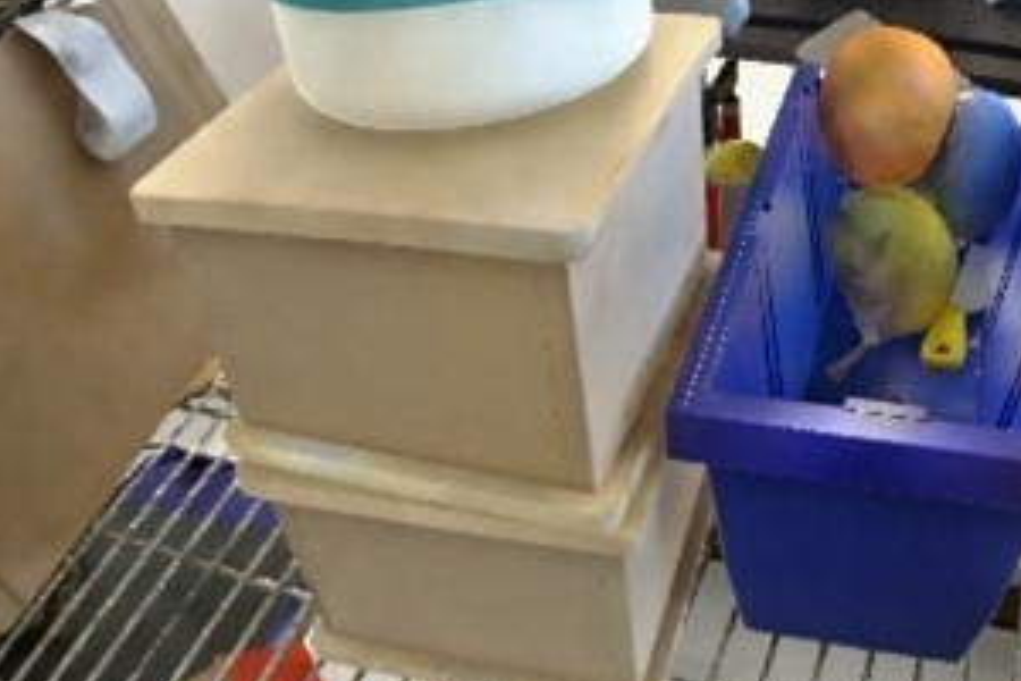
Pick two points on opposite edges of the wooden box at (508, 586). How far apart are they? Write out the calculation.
Actual span ≈ 15.9 cm
Edges: (313, 601), (697, 573)
Apparent span = √((697 − 313)² + (601 − 573)²) = 385 px
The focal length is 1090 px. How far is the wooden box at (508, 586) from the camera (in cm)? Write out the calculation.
Distance = focal length × actual span / apparent span = 1090 × 15.9 / 385 = 45.0 cm
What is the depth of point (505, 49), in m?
0.287
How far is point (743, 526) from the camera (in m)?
0.385
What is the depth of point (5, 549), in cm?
47.2
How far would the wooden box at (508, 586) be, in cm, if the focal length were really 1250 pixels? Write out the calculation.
Distance = focal length × actual span / apparent span = 1250 × 15.9 / 385 = 51.6 cm
